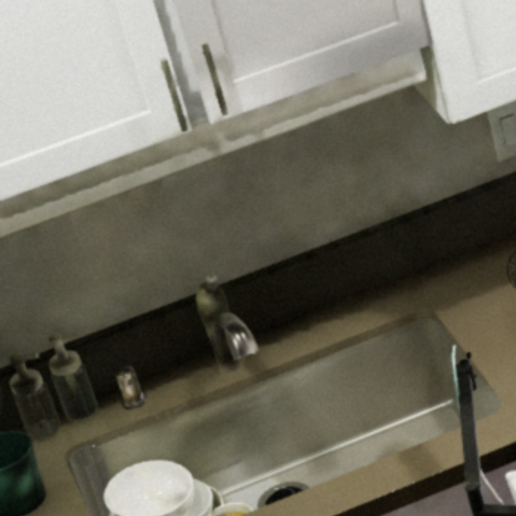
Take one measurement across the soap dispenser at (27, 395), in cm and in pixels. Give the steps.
Real size: about 6.2 cm
Opposite edges: (15, 400), (48, 389)
Apparent size = sqrt((48 - 15)^2 + (400 - 389)^2) = 35 px
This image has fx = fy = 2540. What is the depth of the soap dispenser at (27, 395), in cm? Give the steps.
Distance = focal length * real size / apparent size = 2540 * 6.2 / 35 = 449.9 cm
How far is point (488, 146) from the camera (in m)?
4.727
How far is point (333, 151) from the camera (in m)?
4.610
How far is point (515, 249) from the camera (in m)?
4.757
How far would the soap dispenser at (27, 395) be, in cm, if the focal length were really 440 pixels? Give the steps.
Distance = focal length * real size / apparent size = 440 * 6.2 / 35 = 77.9 cm
